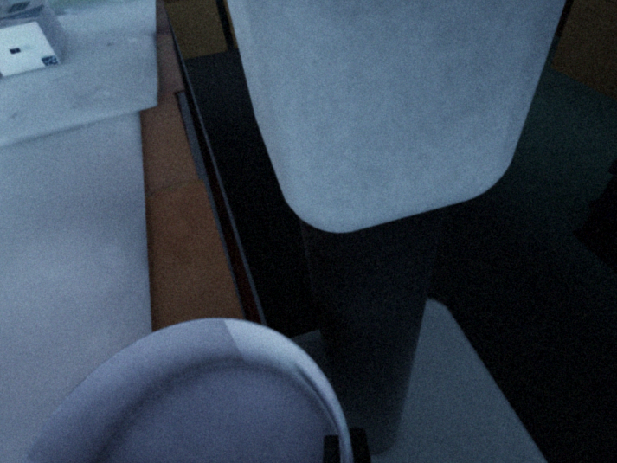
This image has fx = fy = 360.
| pixel [383, 376] to the white box at [41, 41] straight line (cm) | 104.6 |
| pixel [600, 269] to pixel [80, 322] straight line (cm) | 151.1 |
| pixel [476, 418] to pixel [482, 106] straight line (cm) | 73.2 |
| pixel [509, 38] to pixel [255, 273] straight line (cm) | 129.7 |
